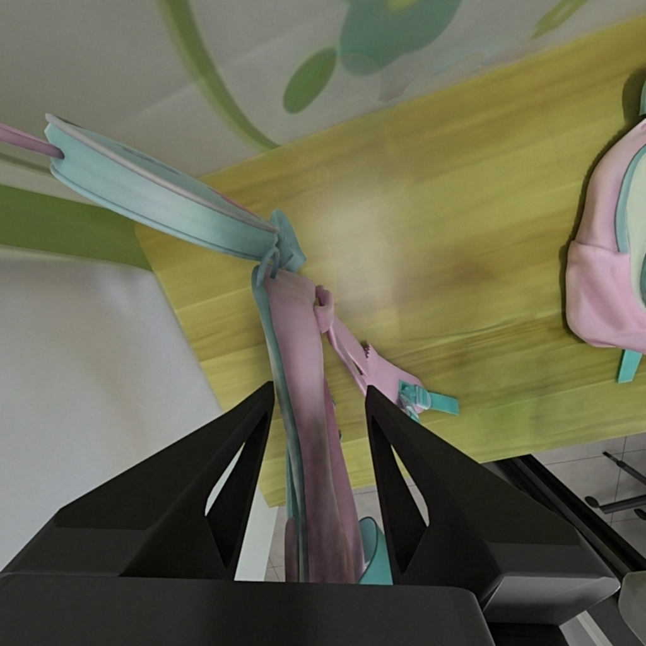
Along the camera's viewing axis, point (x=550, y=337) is 32 cm out.
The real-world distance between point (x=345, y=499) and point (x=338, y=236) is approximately 28 cm.
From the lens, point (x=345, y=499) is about 14 cm away.
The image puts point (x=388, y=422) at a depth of 8 cm.
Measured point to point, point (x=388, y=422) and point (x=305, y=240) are 27 cm apart.
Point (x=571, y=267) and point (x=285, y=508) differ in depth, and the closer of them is point (x=571, y=267).
